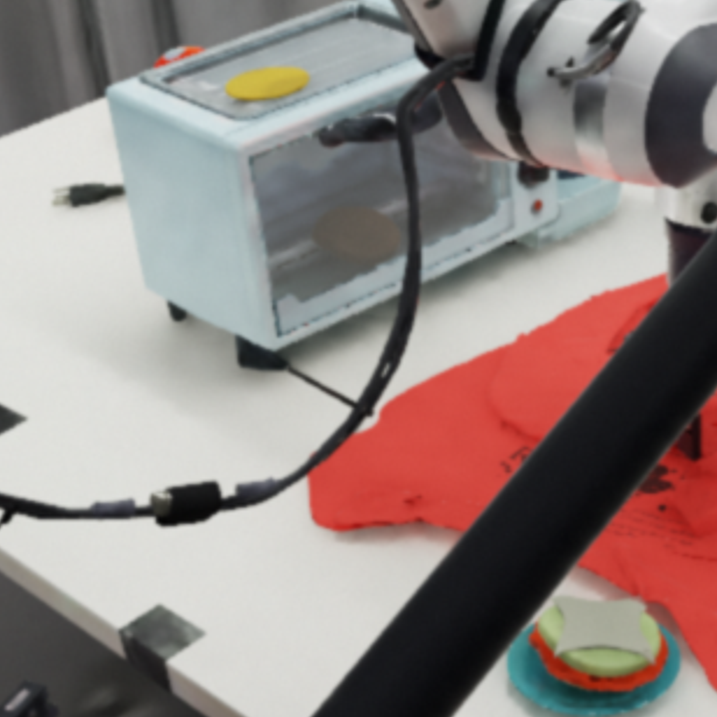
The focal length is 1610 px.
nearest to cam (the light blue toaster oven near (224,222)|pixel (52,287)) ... the light blue toaster oven near (224,222)
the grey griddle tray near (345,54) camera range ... 4 ft
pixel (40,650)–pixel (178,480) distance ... 4 ft
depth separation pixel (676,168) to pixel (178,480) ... 1 ft
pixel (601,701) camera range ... 3 ft
